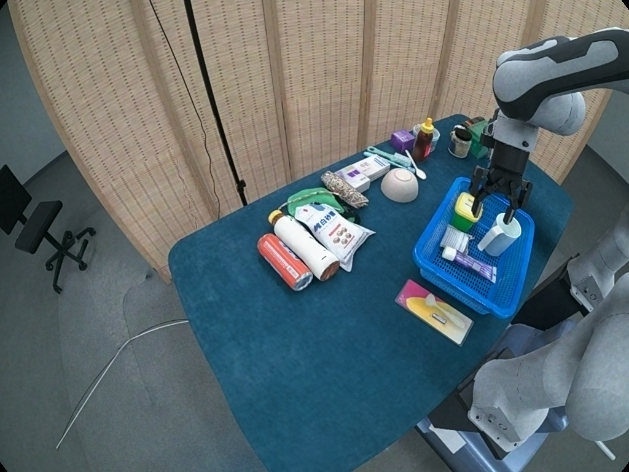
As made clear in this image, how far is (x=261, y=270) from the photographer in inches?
25.26

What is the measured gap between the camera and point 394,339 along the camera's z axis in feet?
1.725

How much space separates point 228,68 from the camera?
0.874 m

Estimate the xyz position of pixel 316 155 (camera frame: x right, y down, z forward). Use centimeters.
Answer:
(1.2, -46.2, 148.1)

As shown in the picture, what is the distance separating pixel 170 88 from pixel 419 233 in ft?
3.268

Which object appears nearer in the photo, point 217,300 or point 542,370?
point 542,370

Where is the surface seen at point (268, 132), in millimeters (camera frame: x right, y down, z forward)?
(-224, -499, 1209)

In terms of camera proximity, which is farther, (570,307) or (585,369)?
(570,307)

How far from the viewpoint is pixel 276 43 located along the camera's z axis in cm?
89.2

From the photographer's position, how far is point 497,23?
812 millimetres

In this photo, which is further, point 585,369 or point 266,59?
point 266,59

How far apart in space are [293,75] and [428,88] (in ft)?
2.721

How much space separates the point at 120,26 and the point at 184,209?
0.897 metres

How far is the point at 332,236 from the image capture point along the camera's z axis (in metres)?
0.647

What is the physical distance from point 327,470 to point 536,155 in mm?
1744

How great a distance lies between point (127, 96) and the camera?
704 mm

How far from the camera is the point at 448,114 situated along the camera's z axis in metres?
1.404
